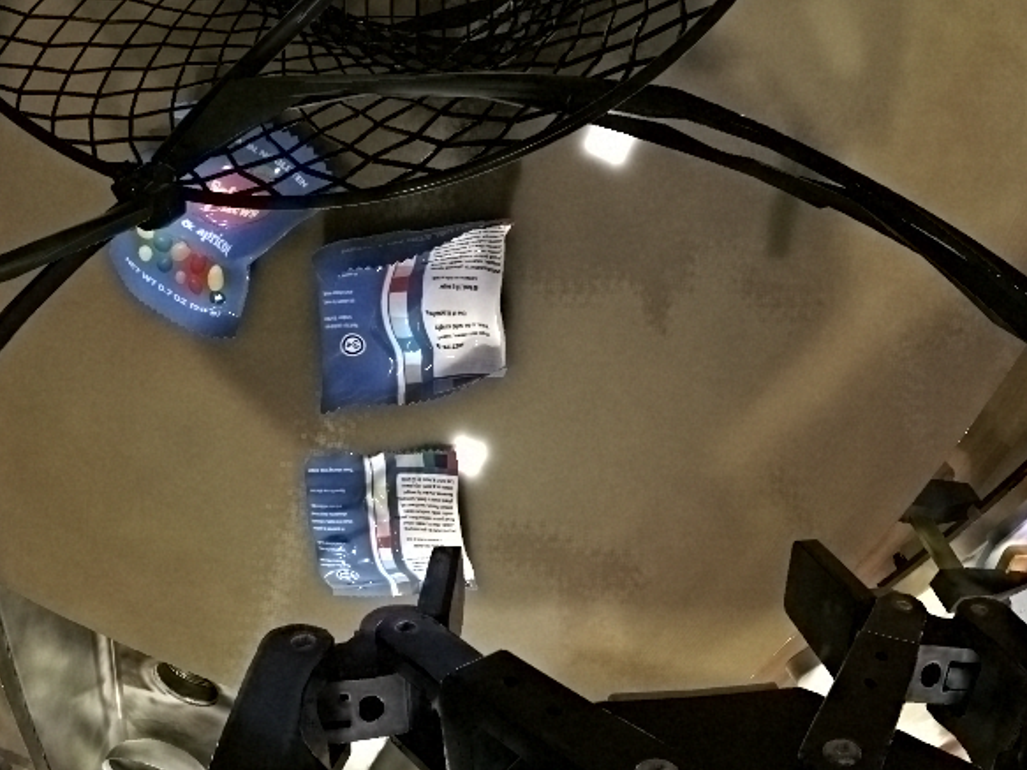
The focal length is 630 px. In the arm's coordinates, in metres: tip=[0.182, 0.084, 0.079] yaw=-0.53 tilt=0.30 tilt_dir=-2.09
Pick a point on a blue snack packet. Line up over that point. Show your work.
Blue snack packet: at (384, 503)
Spot straight below the gripper: (592, 413)
Error right in the image ≈ -0.084 m
Error up in the image ≈ -0.037 m
Image right, in the arm's axes = (cos(yaw), sin(yaw)) = (cos(-0.53), sin(-0.53)) = (0.863, -0.506)
Image up, in the arm's axes = (-sin(yaw), cos(yaw)) = (0.506, 0.863)
Move = error right * image right + error up * image up = -0.084 * (0.863, -0.506) + (-0.037) * (0.506, 0.863) = (-0.091, 0.011) m
Target = tip + move = (0.182, 0.084) + (-0.091, 0.011) = (0.091, 0.095) m
Distance to move = sqrt((-0.091)^2 + 0.011^2) = 0.092 m
Lined up before moving (within 0.02 m)? 0.092 >= 0.02, so no
